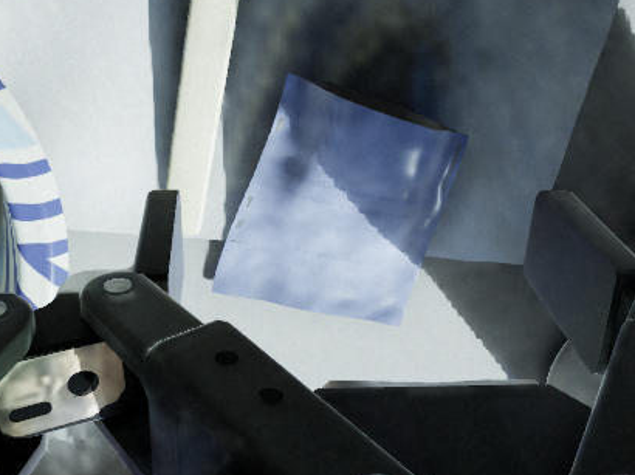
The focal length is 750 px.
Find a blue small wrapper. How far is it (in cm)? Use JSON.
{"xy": [346, 153], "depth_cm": 18.0}
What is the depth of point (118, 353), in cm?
10.7
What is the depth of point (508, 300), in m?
0.228
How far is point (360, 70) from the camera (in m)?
0.197
